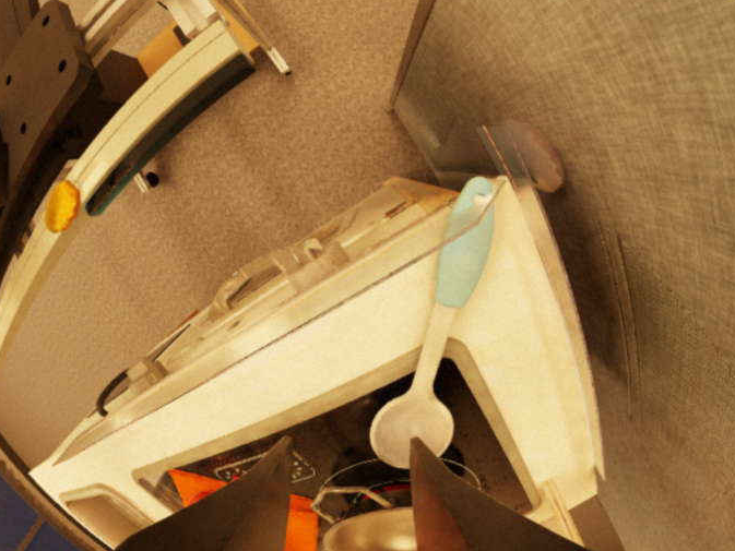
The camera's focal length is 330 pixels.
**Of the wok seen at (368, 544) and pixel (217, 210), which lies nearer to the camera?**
The wok seen at (368, 544).

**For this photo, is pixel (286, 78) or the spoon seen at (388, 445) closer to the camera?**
The spoon seen at (388, 445).

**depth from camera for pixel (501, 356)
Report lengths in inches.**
5.8 inches.

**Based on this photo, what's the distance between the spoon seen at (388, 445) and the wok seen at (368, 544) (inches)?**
4.5 inches.

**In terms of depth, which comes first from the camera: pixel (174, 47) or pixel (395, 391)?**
Pixel (395, 391).

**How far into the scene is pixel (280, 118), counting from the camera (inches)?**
27.1 inches.

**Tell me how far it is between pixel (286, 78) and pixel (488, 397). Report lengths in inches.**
30.3 inches.

